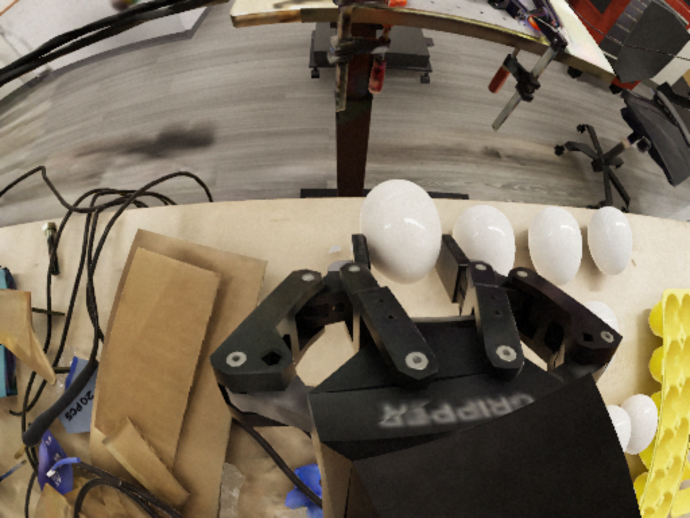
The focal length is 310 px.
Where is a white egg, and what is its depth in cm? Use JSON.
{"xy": [398, 204], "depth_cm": 15.0}
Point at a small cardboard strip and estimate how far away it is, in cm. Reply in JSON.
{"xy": [142, 456], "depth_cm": 14.6}
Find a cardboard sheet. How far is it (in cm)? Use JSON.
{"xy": [163, 312], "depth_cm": 17.3}
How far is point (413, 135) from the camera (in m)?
1.328
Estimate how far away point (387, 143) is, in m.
1.313
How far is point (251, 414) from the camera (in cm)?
8.2
